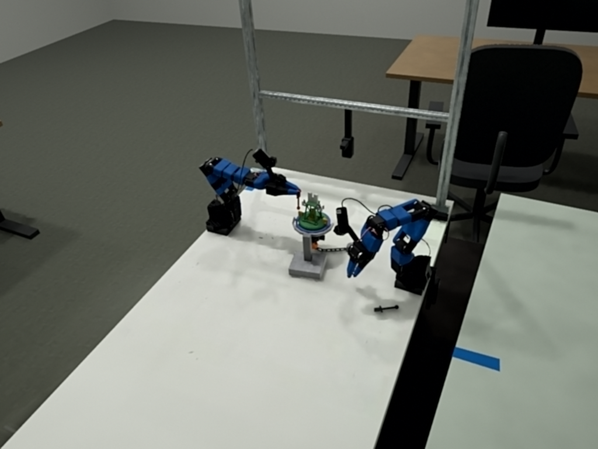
Prompt: Can you tell if pixel (322, 188) is closer to the camera than the tower located at (312, 200)? Yes or no?
Response: No

Prompt: Please compute the straight-line distance between pixel (327, 396) and the tower located at (312, 200). Answer in feet. Round it.
Response: 2

Prompt: From the camera, how far is pixel (555, 160), in feet? Round it.
Response: 7

Prompt: closer to camera: pixel (314, 293) or pixel (327, 396)?
Response: pixel (327, 396)

Prompt: The stand located at (311, 261) is how far from the camera, in feet? Round it.
Response: 5

Prompt: depth from camera for pixel (507, 288)
Answer in feet. Round it.
Response: 4

Prompt: Seen from the camera, which is farther off, pixel (84, 435) or pixel (428, 258)?
Response: pixel (428, 258)

Prompt: How far are the stand located at (311, 261) and pixel (555, 160) from each other, in feet? Round it.
Response: 5

